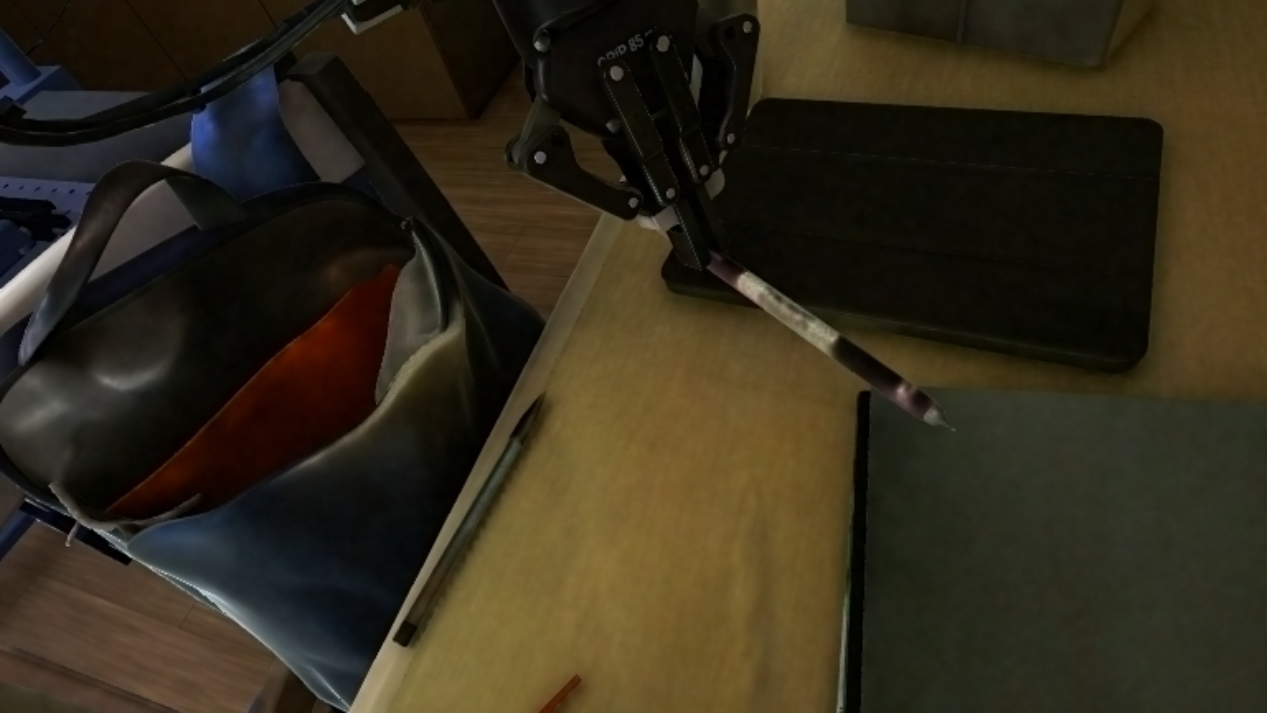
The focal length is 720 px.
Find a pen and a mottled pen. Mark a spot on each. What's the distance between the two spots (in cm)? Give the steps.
Pen: pixel (421, 601), depth ≈ 34.5 cm
Mottled pen: pixel (853, 360), depth ≈ 29.4 cm
Offset across the image ≈ 22.4 cm
Depth offset = 34.5 − 29.4 = 5.1 cm
Straight-line distance = √(offset across the image² + depth offset²) = √(22.4² + 5.1²) = 23.0 cm
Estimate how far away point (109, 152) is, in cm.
72.5
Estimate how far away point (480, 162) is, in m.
1.992
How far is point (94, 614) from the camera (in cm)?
133.3
